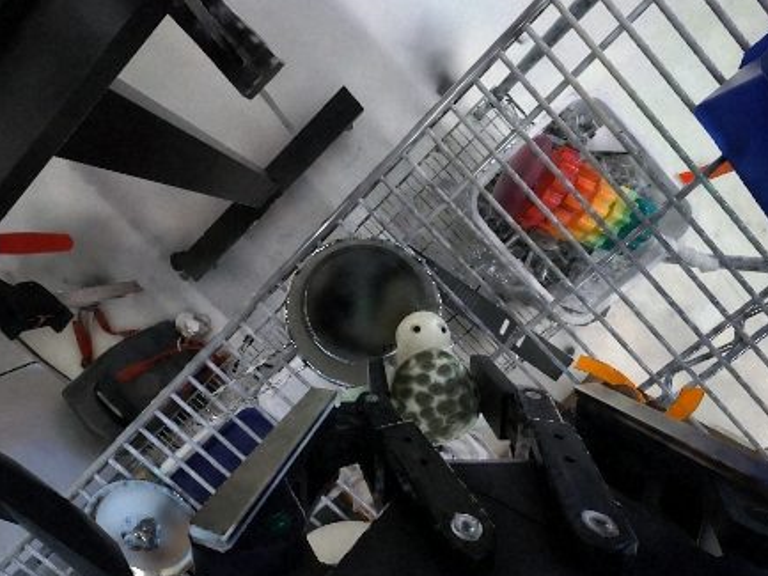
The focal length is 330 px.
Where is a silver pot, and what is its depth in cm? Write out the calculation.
Pixel: (350, 309)
Endpoints: (241, 407), (411, 253)
Apparent size = sqrt((411 - 241)**2 + (407 - 253)**2) = 229 px
Physical size ~ 15.0 cm
Distance = focal length * physical size / apparent size = 330 * 15.0 / 229 = 21.6 cm
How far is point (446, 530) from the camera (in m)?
0.064
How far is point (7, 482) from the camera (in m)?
0.042
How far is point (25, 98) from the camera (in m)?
0.180
